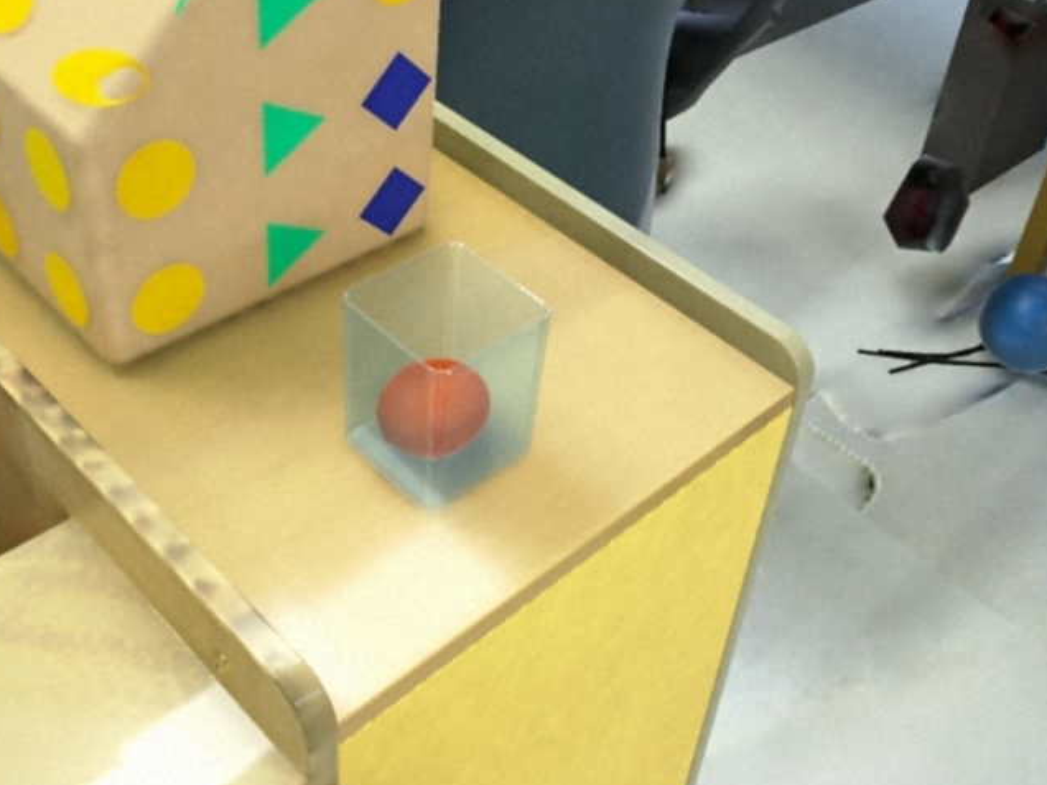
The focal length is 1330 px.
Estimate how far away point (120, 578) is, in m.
0.51
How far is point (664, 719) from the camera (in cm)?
69.8
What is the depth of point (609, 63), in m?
1.27
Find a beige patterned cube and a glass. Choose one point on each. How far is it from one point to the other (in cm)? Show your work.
Beige patterned cube: pixel (160, 18), depth ≈ 49.4 cm
Glass: pixel (481, 318), depth ≈ 54.0 cm
Offset in the image plane ≈ 16.3 cm
Depth offset = 54.0 - 49.4 = 4.6 cm
Straight-line distance = √(offset in the image plane² + depth offset²) = √(16.3² + 4.6²) = 16.9 cm
